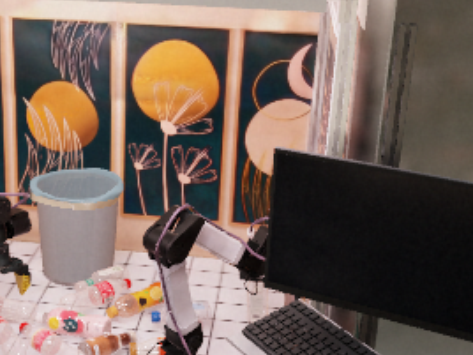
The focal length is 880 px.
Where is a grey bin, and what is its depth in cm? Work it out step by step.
Location: (69, 246)
Edges: (41, 243), (114, 243)
Size in the image = 114 - 41 = 73 px
Actual size ≈ 21.6 cm
Depth = focal length * actual size / size in the image = 880 * 21.6 / 73 = 260.4 cm
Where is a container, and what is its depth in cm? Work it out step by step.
Location: (50, 188)
Edges: (30, 188), (123, 188)
Size in the image = 123 - 30 = 93 px
Actual size ≈ 26.7 cm
Depth = focal length * actual size / size in the image = 880 * 26.7 / 93 = 252.6 cm
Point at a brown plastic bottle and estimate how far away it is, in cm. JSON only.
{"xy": [103, 348], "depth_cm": 217.8}
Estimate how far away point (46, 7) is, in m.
2.64
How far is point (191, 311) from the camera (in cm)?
202.2
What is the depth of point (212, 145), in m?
2.71
